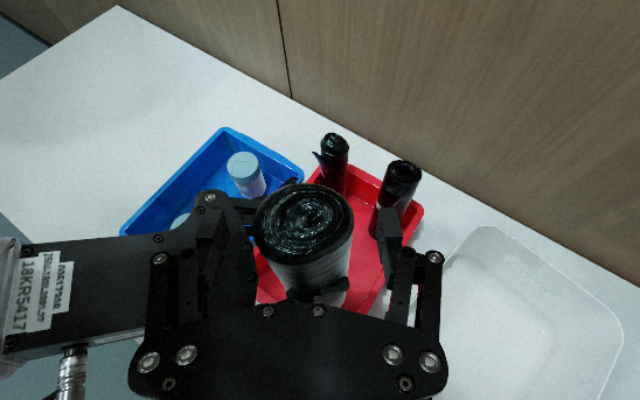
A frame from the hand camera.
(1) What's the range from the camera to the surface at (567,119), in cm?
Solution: 36.4cm.
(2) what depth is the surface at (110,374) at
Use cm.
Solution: 105.3cm.
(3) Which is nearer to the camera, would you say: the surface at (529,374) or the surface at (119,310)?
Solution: The surface at (119,310).
